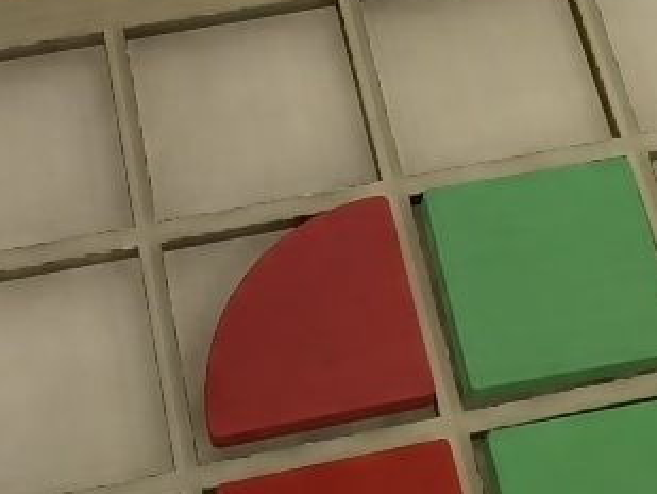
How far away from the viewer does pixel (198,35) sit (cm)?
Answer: approximately 17.7 centimetres
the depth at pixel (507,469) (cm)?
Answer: approximately 15.0 centimetres
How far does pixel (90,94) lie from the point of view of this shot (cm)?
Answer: approximately 17.3 centimetres
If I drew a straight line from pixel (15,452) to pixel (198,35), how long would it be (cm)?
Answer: approximately 5.6 centimetres
